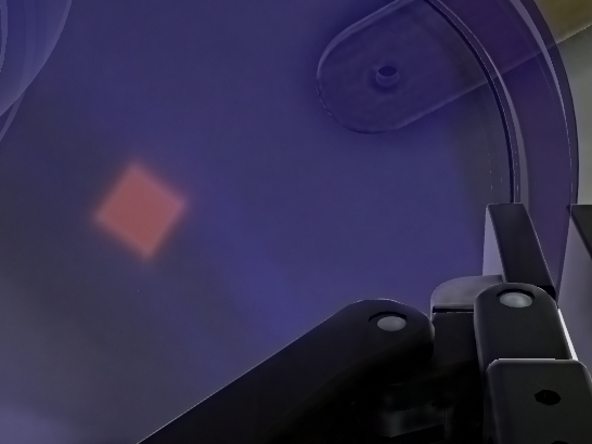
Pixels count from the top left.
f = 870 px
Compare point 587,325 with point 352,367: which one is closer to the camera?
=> point 352,367
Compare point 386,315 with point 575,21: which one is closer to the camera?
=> point 386,315
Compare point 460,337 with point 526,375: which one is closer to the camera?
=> point 526,375
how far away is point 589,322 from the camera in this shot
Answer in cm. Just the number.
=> 14.0
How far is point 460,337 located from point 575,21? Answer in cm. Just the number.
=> 11.7
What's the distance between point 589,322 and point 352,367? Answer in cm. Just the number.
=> 5.2
